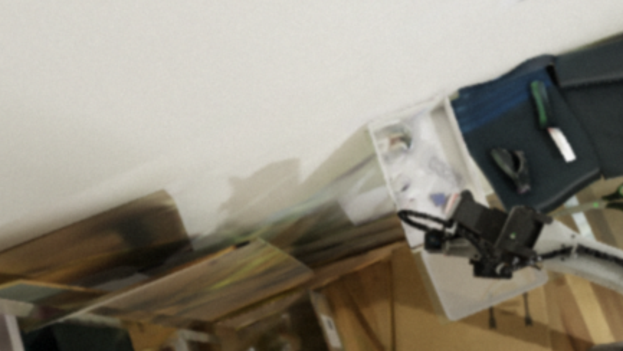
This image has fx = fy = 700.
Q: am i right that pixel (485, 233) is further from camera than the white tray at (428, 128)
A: no
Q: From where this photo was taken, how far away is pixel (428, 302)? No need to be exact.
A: Depth: 2.1 m.
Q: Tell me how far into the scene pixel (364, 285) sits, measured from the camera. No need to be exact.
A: I'd estimate 2.2 m.
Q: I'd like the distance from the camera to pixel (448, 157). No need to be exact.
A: About 1.3 m.
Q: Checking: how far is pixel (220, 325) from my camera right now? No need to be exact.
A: Maybe 2.1 m.
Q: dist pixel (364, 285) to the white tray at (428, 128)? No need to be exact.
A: About 1.0 m apart.
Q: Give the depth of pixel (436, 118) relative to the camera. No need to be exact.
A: 1.4 m.
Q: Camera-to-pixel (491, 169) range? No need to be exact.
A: I'd say 1.3 m.
